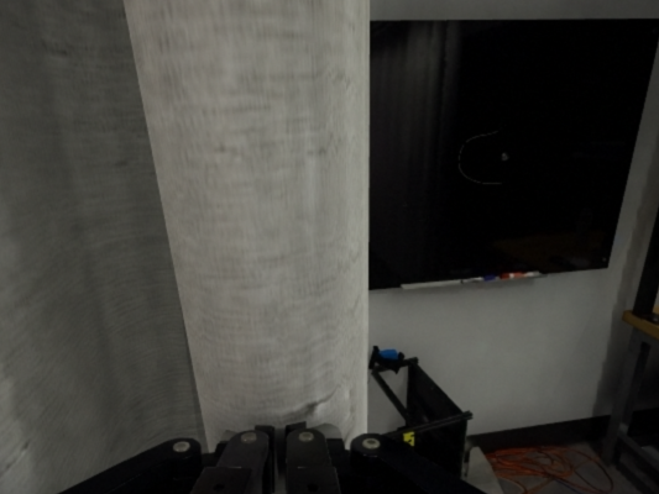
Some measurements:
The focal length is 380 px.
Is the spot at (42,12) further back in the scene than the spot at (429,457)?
Nope.
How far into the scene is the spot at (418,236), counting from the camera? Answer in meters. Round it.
From the lens, the spot at (418,236) is about 1.4 m away.
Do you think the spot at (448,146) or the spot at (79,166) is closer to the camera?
Comparing the spot at (448,146) with the spot at (79,166), the nearer to the camera is the spot at (79,166).
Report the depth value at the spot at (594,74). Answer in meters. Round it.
The photo places the spot at (594,74) at a depth of 1.4 m.
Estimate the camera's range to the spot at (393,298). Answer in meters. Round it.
The depth of the spot at (393,298) is 1.5 m.
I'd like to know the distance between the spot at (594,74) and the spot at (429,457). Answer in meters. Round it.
Measured point to point, the spot at (594,74) and the spot at (429,457) are 1.5 m apart.
